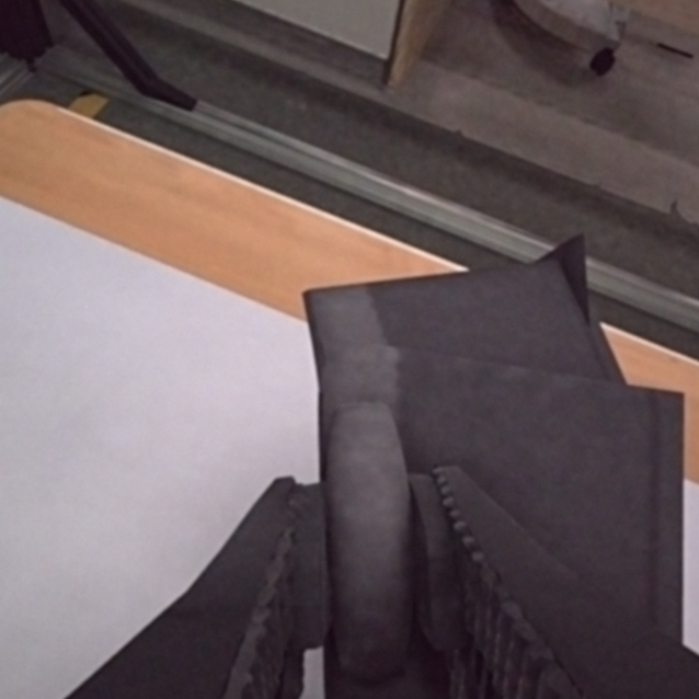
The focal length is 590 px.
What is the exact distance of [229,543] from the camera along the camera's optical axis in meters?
0.074

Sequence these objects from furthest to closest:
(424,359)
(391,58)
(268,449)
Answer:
1. (391,58)
2. (268,449)
3. (424,359)

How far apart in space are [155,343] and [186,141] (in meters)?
1.074

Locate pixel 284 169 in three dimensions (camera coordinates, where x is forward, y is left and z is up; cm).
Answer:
(126.4, 13.5, 37.6)

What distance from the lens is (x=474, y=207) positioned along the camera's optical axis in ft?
4.226

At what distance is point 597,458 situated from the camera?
4.12 inches

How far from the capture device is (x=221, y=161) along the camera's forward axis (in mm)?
1260

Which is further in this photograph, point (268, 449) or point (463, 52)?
point (463, 52)

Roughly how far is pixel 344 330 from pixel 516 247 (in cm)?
117.4

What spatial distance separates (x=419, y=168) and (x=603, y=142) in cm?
50.1

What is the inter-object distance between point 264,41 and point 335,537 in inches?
63.55

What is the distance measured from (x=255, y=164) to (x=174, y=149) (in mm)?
168

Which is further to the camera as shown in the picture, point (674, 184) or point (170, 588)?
point (674, 184)

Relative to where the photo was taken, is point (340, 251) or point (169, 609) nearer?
point (169, 609)

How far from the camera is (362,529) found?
8.3cm

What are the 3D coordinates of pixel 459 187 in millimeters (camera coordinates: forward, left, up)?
(1312, -242, 354)

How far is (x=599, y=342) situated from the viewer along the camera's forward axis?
0.134 metres

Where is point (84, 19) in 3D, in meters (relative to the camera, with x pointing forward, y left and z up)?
(1.173, 0.502, 0.627)

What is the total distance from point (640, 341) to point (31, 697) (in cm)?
37.5

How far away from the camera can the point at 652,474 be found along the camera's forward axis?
0.104 meters

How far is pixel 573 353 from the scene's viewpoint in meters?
0.128

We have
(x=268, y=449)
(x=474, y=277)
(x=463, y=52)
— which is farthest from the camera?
(x=463, y=52)

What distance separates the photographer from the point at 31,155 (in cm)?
39.2
